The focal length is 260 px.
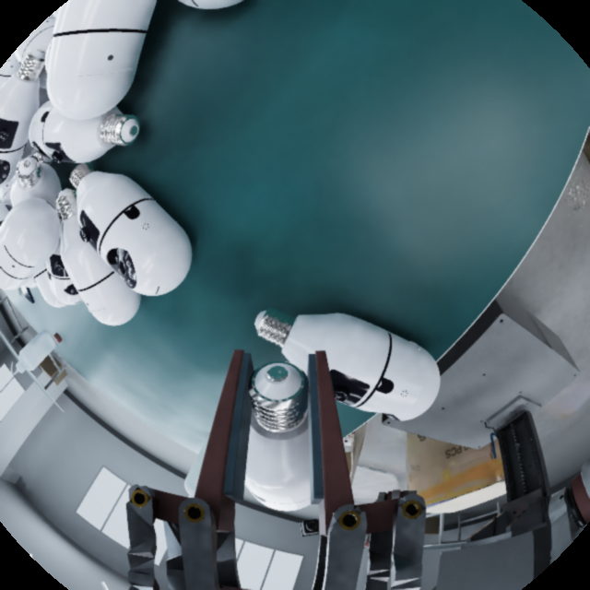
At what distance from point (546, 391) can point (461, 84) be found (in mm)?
997

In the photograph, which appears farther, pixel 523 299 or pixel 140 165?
pixel 523 299

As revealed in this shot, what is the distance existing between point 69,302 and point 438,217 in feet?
1.314

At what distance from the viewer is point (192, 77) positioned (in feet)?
0.427

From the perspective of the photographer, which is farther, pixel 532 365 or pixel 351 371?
pixel 532 365

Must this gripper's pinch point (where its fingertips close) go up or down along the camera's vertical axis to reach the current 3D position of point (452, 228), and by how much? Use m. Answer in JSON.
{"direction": "up", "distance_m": 0.079}

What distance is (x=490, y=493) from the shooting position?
0.711 meters

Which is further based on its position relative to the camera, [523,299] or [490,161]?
[523,299]

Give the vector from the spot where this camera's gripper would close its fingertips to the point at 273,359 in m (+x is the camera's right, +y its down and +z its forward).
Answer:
(-0.016, 0.034, 0.153)

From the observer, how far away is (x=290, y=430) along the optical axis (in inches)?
3.95

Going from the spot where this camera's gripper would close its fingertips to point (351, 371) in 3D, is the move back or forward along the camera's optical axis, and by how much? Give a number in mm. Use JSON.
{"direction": "forward", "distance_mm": 48}

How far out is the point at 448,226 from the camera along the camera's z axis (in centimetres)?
14.9

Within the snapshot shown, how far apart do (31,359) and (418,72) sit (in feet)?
3.199

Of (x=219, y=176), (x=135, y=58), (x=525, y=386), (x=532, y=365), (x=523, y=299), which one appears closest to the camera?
(x=135, y=58)

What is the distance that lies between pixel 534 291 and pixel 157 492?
1.257m

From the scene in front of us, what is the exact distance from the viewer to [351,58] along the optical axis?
10.6 cm

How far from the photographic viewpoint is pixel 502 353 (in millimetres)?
514

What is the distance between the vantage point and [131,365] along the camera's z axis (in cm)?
39.0

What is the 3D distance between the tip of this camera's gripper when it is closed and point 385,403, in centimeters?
9.6

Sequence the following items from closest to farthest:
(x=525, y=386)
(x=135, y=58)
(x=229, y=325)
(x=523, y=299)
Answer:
(x=135, y=58) → (x=229, y=325) → (x=525, y=386) → (x=523, y=299)

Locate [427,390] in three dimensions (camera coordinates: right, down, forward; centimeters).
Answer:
(9.5, 6.8, 15.8)

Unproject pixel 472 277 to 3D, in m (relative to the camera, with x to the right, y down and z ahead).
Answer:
(0.134, -0.013, 0.162)

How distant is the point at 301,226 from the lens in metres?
0.178

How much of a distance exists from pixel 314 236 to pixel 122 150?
0.198 m

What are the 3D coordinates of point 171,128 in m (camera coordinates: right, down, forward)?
(-0.097, -0.131, 0.156)

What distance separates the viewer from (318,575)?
0.049m

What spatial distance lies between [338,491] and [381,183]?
16.3 cm
